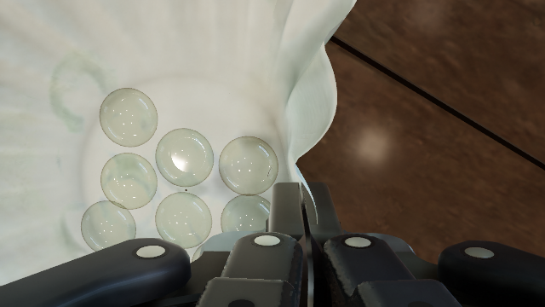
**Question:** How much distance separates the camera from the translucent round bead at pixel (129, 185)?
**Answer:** 17.4cm.

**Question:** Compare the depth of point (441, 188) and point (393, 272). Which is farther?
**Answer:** Point (441, 188).

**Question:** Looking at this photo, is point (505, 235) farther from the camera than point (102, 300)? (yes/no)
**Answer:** Yes.

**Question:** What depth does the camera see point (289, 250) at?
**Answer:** 9.2cm.

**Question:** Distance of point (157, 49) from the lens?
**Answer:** 16.7cm.

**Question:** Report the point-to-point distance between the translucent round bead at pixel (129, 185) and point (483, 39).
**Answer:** 14.4cm.

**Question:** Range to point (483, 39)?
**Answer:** 22.2cm.

